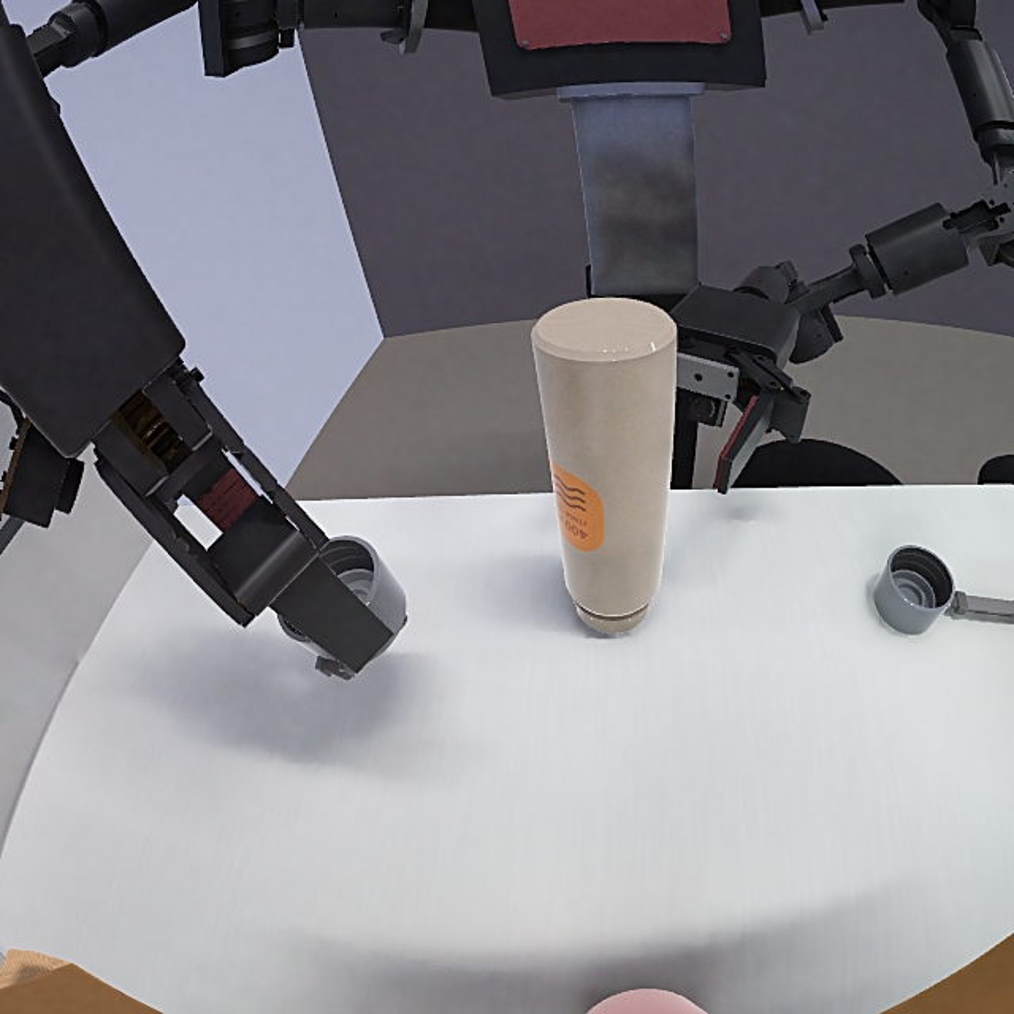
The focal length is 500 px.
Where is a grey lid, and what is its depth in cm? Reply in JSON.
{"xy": [922, 590], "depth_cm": 25.4}
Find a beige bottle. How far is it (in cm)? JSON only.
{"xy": [585, 415], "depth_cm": 18.1}
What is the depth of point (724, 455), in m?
0.23
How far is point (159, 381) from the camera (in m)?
0.09
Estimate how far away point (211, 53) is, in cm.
33.1
